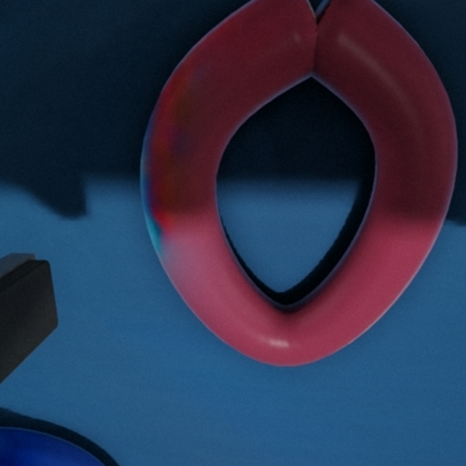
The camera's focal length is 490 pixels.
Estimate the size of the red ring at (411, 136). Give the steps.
Physical size ≈ 6.9 cm
Opposite edges: (177, 292), (421, 48)
Apparent size = √((421 − 177)² + (292 − 48)²) = 345 px
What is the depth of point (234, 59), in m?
0.08
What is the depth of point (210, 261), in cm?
10.7
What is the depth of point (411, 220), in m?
0.10
